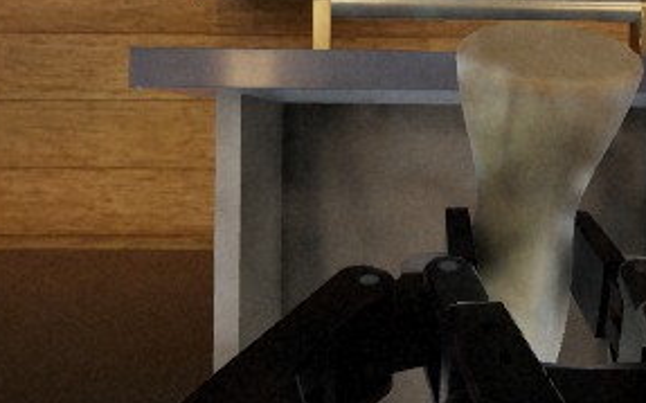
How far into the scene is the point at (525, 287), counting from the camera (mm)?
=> The camera is 142 mm from the point at (525, 287).
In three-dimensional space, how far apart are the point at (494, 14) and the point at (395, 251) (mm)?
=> Somewhere around 168 mm.
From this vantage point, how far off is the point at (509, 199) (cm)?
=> 12.9 cm from the camera.
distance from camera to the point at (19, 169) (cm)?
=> Close to 122.8 cm.
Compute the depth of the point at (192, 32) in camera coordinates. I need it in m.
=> 1.129 m.
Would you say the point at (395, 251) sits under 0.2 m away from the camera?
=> No.
